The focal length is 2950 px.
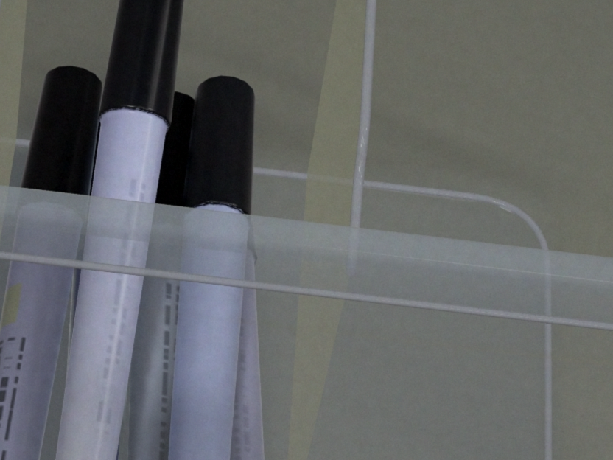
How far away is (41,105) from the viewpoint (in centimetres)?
77.5

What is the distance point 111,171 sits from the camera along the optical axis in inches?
28.67

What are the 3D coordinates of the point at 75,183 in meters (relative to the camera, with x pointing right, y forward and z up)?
(-0.059, 0.760, 0.012)

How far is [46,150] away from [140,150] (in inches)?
1.65

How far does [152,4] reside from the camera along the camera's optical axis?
2.444ft

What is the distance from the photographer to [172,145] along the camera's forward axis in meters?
0.78

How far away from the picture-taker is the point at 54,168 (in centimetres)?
76.0

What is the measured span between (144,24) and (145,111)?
0.078ft

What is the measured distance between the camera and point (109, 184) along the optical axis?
0.73 metres

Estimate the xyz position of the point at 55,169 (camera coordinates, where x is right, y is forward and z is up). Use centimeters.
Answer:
(-6.5, 76.0, 1.6)

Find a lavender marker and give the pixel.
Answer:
(134, 169)

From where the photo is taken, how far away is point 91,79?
0.78m

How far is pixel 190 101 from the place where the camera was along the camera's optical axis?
0.79 meters

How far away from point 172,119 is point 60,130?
3.2cm

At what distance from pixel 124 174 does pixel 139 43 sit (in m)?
0.04
